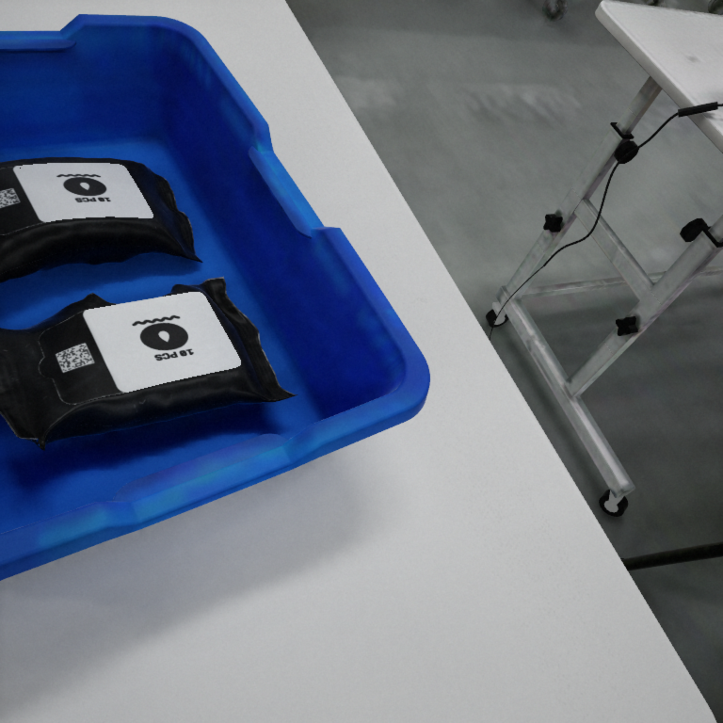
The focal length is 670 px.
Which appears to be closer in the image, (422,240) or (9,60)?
(9,60)

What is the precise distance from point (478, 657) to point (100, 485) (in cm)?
20.4

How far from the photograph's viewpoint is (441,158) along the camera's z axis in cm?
193.9

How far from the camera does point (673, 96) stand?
3.190 ft

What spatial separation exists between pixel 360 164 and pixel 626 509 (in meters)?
1.112

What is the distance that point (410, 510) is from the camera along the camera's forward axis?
0.371 metres

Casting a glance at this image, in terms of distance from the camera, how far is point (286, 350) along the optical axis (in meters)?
0.402

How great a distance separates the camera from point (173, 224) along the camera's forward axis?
1.371ft

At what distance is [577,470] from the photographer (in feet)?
4.635

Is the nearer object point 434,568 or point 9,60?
point 434,568

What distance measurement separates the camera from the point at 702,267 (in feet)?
3.575

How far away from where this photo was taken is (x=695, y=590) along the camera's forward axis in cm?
132.3

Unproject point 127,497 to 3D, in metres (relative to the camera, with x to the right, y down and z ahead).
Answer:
(-0.089, 0.052, 0.258)

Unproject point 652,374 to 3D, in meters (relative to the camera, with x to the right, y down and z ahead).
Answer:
(0.719, 0.031, 1.663)

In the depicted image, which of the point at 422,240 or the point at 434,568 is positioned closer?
the point at 434,568

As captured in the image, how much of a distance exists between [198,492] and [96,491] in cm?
8.5

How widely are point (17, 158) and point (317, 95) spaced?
0.254 m

